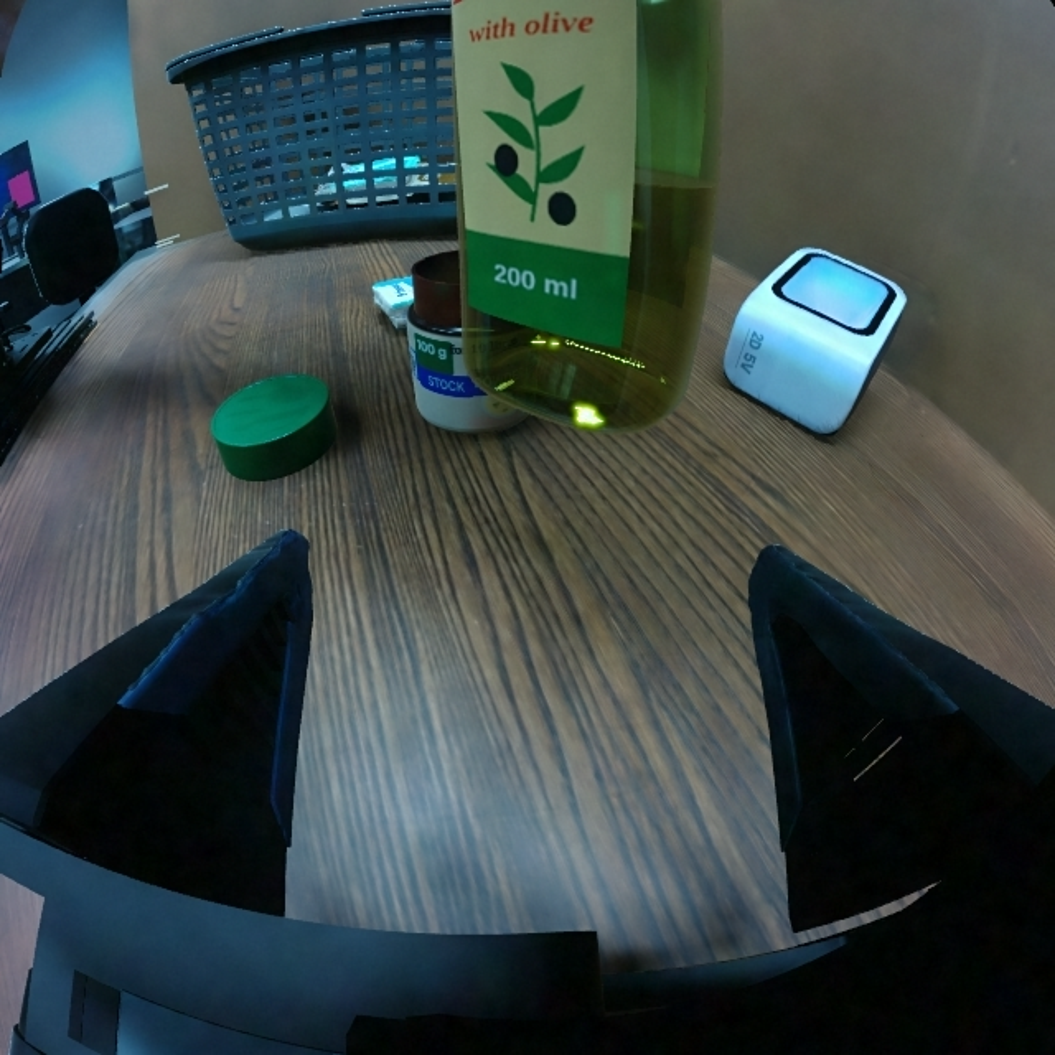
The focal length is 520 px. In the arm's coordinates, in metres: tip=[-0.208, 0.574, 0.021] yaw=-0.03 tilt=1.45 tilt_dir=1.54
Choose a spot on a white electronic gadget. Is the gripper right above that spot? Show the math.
White electronic gadget: pixel (798, 365)
Spot straight below the gripper: (524, 716)
Gap right in the picture ~ 0.157 m
Gap up in the picture ~ 0.188 m
Picture right, in the arm's axes = (cos(yaw), sin(yaw)) = (cos(-0.03), sin(-0.03)) = (1.000, -0.030)
Picture up, in the arm's axes = (-sin(yaw), cos(yaw)) = (0.030, 1.000)
Move = gap right * picture right + gap up * picture up = 0.157 * (1.000, -0.030) + 0.188 * (0.030, 1.000) = (0.163, 0.183) m
Target = tip + move = (-0.208, 0.574) + (0.163, 0.183) = (-0.045, 0.757) m
Distance to move = sqrt(0.163**2 + 0.183**2) = 0.245 m
Lined up (within 0.02 m)? 0.245 >= 0.02, so no
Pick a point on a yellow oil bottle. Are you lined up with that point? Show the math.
Yellow oil bottle: pixel (574, 300)
Spot straight below the gripper: (524, 716)
Gap right in the picture ~ 0.006 m
Gap up in the picture ~ 0.037 m
Picture right, in the arm's axes = (cos(yaw), sin(yaw)) = (cos(-0.03), sin(-0.03)) = (1.000, -0.030)
Picture up, in the arm's axes = (-sin(yaw), cos(yaw)) = (0.030, 1.000)
Move = gap right * picture right + gap up * picture up = 0.006 * (1.000, -0.030) + 0.037 * (0.030, 1.000) = (0.007, 0.037) m
Target = tip + move = (-0.208, 0.574) + (0.007, 0.037) = (-0.201, 0.611) m
Distance to move = sqrt(0.007**2 + 0.037**2) = 0.038 m
Lined up (within 0.02 m)? 0.038 >= 0.02, so no
